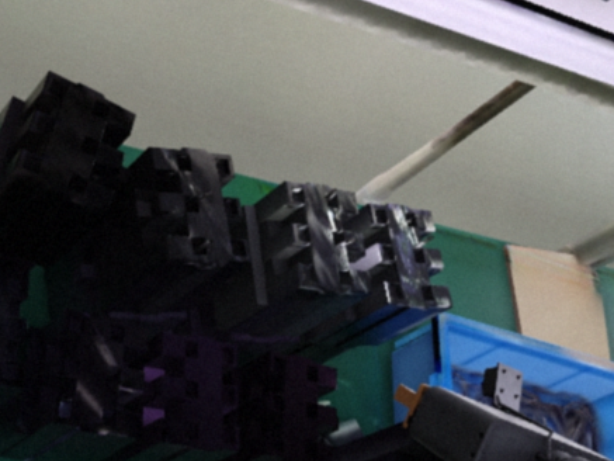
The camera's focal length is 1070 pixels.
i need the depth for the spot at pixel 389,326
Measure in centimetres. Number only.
107.5
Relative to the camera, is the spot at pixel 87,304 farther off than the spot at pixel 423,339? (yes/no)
No.
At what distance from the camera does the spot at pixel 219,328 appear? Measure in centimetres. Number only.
103.4
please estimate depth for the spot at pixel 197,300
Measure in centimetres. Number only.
99.7
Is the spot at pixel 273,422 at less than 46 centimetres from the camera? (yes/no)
No.
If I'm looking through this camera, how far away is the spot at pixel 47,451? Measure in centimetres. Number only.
97.4
